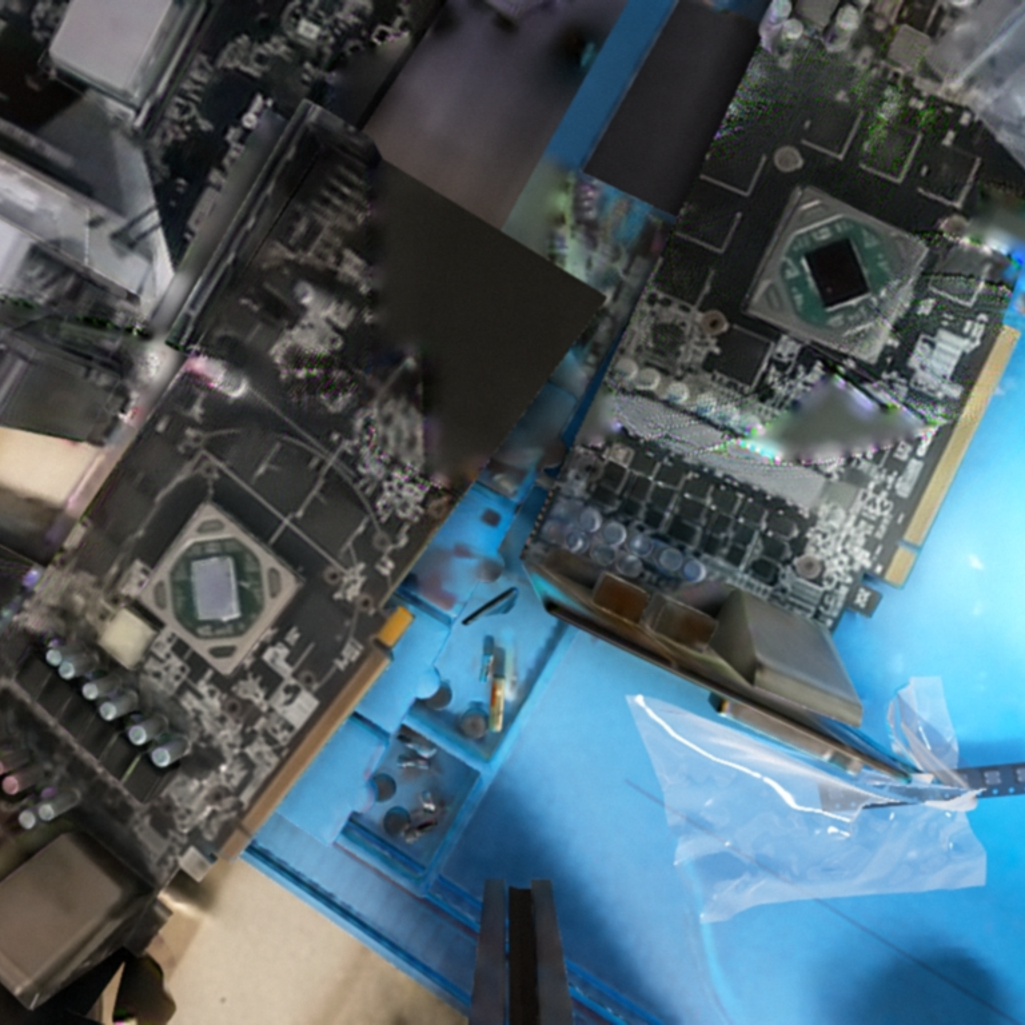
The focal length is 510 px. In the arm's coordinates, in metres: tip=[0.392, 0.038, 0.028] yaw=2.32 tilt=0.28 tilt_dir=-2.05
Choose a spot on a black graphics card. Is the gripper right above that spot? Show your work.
Black graphics card: pixel (343, 470)
Where the gripper would land: (532, 782)
Error right in the image ≈ -0.056 m
Error up in the image ≈ 0.101 m
Image right, in the arm's axes = (cos(yaw), sin(yaw)) = (cos(2.32), sin(2.32)) = (-0.681, 0.732)
Image up, in the arm's axes = (-sin(yaw), cos(yaw)) = (-0.732, -0.681)
Move = error right × image right + error up × image up = -0.056 × (-0.681, 0.732) + 0.101 × (-0.732, -0.681) = (-0.036, -0.110) m
Target = tip + move = (0.392, 0.038) + (-0.036, -0.110) = (0.356, -0.072) m
Distance to move = √((-0.036)² + (-0.110)²) = 0.116 m
Lined up (within 0.02 m)? 0.116 ≥ 0.02, so no
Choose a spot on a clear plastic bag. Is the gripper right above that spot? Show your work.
Clear plastic bag: pixel (748, 808)
Where the gripper would land: (532, 782)
Error right in the image ≈ 0.067 m
Error up in the image ≈ -0.003 m
Image right, in the arm's axes = (cos(yaw), sin(yaw)) = (cos(2.32), sin(2.32)) = (-0.681, 0.732)
Image up, in the arm's axes = (-sin(yaw), cos(yaw)) = (-0.732, -0.681)
Move = error right × image right + error up × image up = 0.067 × (-0.681, 0.732) + (-0.003) × (-0.732, -0.681) = (-0.043, 0.051) m
Target = tip + move = (0.392, 0.038) + (-0.043, 0.051) = (0.349, 0.089) m
Distance to move = √((-0.043)² + 0.051²) = 0.067 m
Lined up (within 0.02 m)? 0.067 ≥ 0.02, so no
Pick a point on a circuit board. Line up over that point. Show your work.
Circuit board: pixel (840, 199)
Where the gripper would land: (532, 782)
Error right in the image ≈ 0.093 m
Error up in the image ≈ 0.181 m
Image right, in the arm's axes = (cos(yaw), sin(yaw)) = (cos(2.32), sin(2.32)) = (-0.681, 0.732)
Image up, in the arm's axes = (-sin(yaw), cos(yaw)) = (-0.732, -0.681)
Move = error right × image right + error up × image up = 0.093 × (-0.681, 0.732) + 0.181 × (-0.732, -0.681) = (-0.196, -0.055) m
Target = tip + move = (0.392, 0.038) + (-0.196, -0.055) = (0.196, -0.017) m
Distance to move = √((-0.196)² + (-0.055)²) = 0.204 m
Lined up already (within 0.02 m)? 0.204 ≥ 0.02, so no
